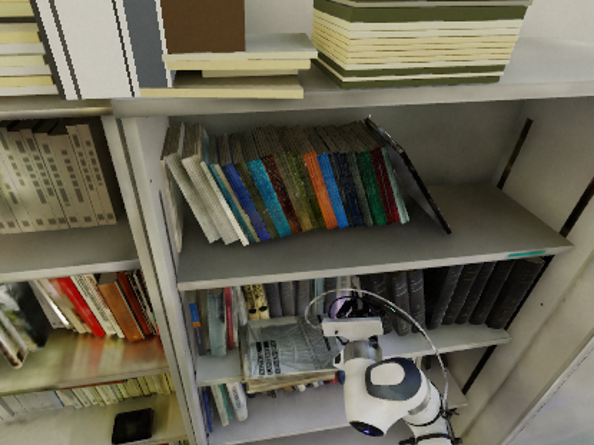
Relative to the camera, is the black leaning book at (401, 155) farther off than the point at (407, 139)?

no

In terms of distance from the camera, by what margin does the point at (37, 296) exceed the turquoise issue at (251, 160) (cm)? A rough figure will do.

17 centimetres

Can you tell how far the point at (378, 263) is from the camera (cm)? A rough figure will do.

82 centimetres

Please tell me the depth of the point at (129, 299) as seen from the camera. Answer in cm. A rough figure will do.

88 centimetres

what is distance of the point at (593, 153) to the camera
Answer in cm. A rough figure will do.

86 centimetres

